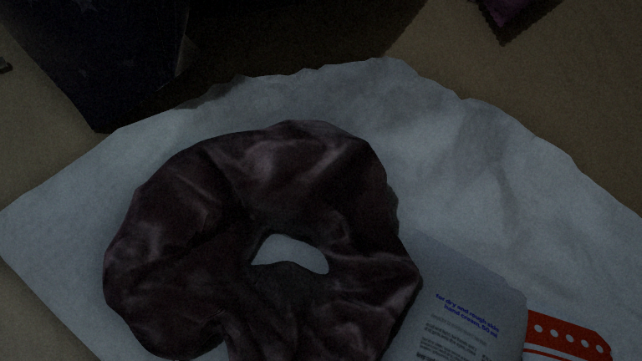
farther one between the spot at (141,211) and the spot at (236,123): the spot at (236,123)
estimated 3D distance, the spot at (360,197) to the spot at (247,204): 3.9 centimeters
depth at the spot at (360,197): 21.1 centimeters
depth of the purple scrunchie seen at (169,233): 19.8 centimeters
